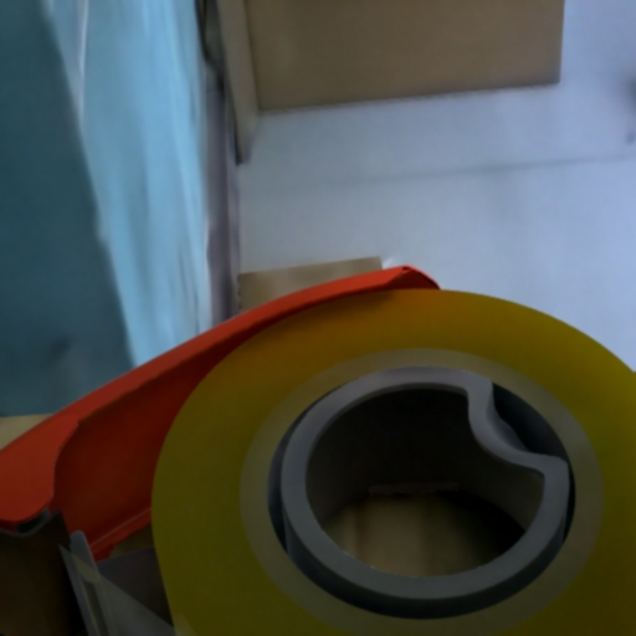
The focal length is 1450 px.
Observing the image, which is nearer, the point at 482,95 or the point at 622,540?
the point at 622,540

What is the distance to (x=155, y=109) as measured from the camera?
1.06m

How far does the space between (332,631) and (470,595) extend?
0.03m

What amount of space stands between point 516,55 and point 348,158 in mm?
240

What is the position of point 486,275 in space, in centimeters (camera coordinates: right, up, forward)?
(18.0, 4.6, 154.9)

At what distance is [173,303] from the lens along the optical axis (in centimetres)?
105.6

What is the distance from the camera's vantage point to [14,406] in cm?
84.6

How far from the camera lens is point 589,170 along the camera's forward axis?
1.65m

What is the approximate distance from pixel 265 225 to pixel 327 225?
0.07 meters

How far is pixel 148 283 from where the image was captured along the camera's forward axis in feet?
3.04

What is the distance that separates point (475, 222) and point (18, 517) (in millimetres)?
1292

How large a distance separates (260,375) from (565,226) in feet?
4.09

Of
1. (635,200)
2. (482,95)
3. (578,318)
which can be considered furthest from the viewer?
(482,95)

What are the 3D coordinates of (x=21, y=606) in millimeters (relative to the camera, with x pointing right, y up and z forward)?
(-76, -75, 373)

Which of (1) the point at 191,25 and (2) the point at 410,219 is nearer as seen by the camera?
(1) the point at 191,25

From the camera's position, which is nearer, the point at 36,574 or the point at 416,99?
the point at 36,574

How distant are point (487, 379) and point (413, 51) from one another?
1.39 meters

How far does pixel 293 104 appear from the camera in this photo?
176.5 cm

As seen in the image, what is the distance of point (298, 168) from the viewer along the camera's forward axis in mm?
1694

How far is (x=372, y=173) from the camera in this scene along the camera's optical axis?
1.68 metres

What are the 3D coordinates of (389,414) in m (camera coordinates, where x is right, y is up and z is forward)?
(0.019, -0.026, 0.391)

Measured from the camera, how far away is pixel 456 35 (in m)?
1.71

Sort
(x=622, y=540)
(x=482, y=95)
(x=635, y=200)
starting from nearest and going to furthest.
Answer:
(x=622, y=540) → (x=635, y=200) → (x=482, y=95)
